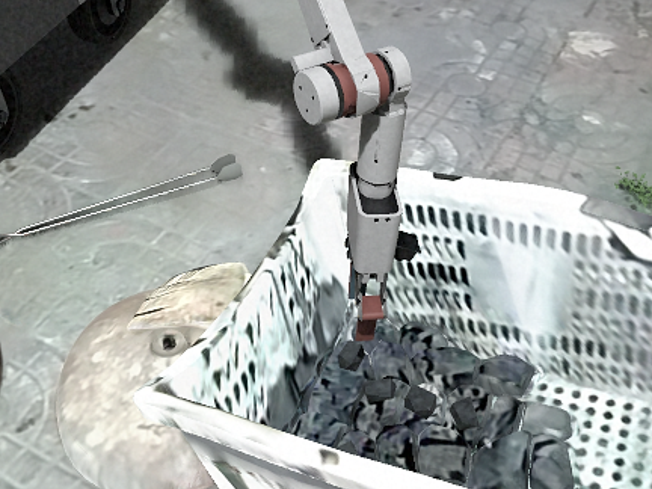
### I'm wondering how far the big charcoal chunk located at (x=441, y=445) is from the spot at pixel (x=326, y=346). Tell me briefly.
I'd say 197 mm.

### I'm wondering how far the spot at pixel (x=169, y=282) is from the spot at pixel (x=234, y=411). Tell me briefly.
I'd say 275 mm.

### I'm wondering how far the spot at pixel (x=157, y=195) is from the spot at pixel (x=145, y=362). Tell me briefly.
I'd say 372 mm.

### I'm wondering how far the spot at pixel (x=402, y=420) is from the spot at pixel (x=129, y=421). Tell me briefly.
I'd say 318 mm.

